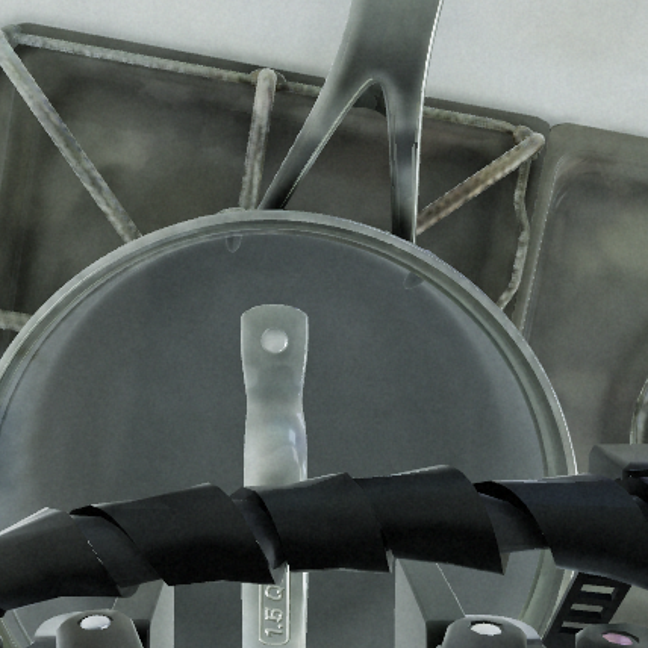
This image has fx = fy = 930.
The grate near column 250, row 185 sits 0.333 m from the camera.
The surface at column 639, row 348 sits 0.401 m from the camera.
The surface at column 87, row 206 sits 0.381 m from the camera.
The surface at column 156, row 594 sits 0.158 m from the camera.
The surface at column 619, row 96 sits 0.375 m from the camera.
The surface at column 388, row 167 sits 0.389 m from the camera.
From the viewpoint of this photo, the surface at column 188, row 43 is 0.360 m away.
